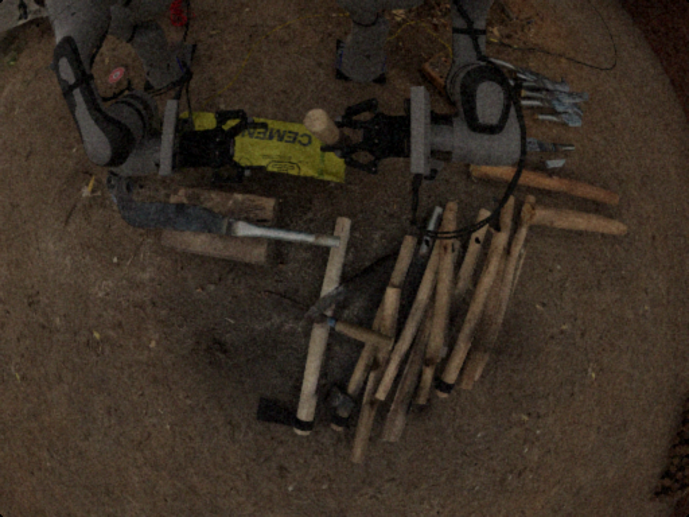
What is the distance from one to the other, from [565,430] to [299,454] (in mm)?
1057

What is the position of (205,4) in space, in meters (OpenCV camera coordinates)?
(-0.589, -1.072, 0.821)

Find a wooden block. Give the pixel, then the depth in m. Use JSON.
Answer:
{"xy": [230, 201], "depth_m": 0.663}

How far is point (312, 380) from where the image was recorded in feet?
2.292

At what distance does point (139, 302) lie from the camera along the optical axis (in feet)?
2.331

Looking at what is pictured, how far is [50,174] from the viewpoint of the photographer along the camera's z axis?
2.300ft

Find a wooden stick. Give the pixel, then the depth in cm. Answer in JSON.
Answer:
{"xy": [505, 288], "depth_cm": 79.4}

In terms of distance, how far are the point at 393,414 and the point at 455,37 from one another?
2.818ft

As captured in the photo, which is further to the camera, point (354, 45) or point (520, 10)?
point (520, 10)

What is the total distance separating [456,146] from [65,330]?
48.22 inches

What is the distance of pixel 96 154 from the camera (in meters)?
0.337

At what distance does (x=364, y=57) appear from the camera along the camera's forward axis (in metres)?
0.761

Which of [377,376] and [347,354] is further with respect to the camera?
[347,354]

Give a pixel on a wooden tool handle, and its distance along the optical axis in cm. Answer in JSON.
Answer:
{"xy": [319, 129], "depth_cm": 39.5}

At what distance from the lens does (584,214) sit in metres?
0.824

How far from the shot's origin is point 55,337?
0.651 m

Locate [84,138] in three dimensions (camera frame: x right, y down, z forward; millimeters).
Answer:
(-423, -196, 318)

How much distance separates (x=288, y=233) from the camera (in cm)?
64.4

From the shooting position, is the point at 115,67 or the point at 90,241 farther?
the point at 115,67

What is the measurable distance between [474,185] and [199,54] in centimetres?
108.6
